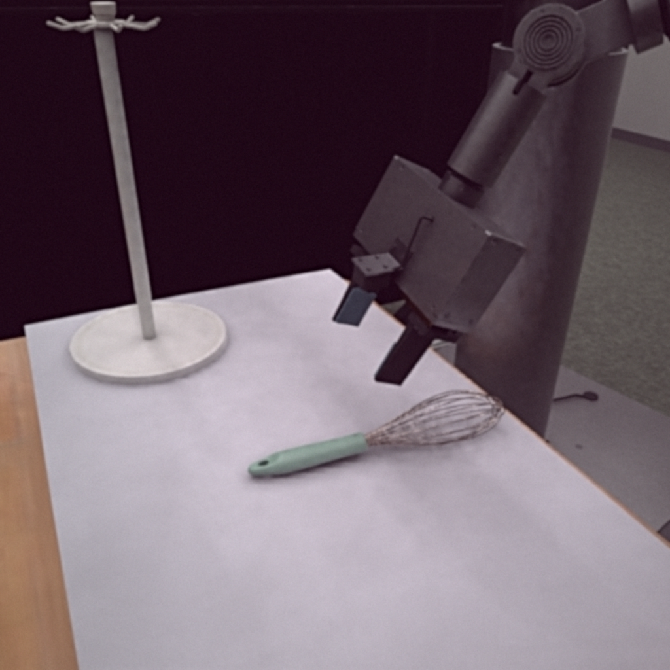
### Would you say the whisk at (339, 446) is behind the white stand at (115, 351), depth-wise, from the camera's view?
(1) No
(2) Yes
1

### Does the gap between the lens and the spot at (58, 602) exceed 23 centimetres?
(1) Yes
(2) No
1

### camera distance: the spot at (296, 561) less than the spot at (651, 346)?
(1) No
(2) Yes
2

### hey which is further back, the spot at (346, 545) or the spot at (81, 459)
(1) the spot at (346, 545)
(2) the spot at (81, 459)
2

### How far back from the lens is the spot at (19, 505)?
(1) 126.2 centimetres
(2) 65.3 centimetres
2

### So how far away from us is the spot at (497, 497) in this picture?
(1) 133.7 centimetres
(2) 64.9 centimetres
2

